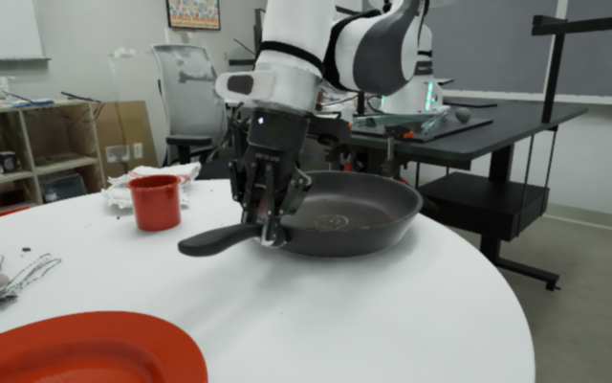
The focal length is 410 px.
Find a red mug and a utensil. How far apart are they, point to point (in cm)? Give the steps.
Red mug: pixel (158, 190), depth ≈ 69.7 cm
Utensil: pixel (5, 299), depth ≈ 51.3 cm
Offset across the image ≈ 18.4 cm
Depth offset = 69.7 − 51.3 = 18.4 cm
Total distance = √(offset across the image² + depth offset²) = √(18.4² + 18.4²) = 26.0 cm
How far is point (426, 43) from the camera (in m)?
1.110
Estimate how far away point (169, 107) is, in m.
2.107
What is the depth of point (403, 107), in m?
1.147
